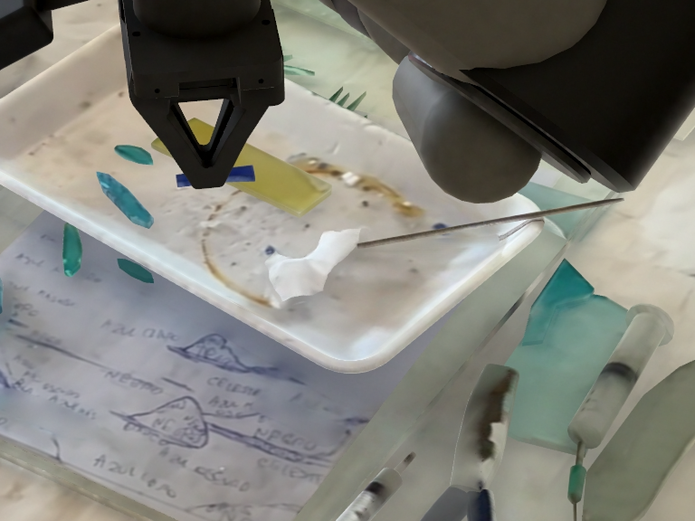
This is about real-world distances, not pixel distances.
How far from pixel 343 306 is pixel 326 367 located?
0.191 feet

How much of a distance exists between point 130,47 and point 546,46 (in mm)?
432

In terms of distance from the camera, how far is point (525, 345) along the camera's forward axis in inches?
43.42

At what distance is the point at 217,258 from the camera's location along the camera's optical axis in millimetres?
1147

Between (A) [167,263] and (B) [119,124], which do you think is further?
(B) [119,124]

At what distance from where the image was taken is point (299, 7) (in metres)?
1.31

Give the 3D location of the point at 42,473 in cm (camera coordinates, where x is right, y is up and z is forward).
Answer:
(-13.3, -9.3, 104.7)

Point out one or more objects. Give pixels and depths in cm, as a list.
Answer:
- white tissue [296, 272]: 112.4 cm
- pliers [482, 449]: 103.2 cm
- skewer [574, 208]: 113.7 cm
- syringe [629, 357]: 107.2 cm

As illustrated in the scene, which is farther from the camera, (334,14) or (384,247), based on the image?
(334,14)

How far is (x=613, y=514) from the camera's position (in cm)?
102.2

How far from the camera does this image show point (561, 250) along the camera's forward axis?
1.15 meters

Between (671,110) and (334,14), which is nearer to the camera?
(671,110)

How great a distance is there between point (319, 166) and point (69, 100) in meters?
0.14

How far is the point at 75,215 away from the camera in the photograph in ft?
3.77

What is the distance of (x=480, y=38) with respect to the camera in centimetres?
63.5

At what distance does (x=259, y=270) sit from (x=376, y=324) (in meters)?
0.07

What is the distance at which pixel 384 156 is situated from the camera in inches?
46.96

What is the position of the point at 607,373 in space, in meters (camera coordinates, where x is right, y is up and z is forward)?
(0.115, -0.050, 1.065)
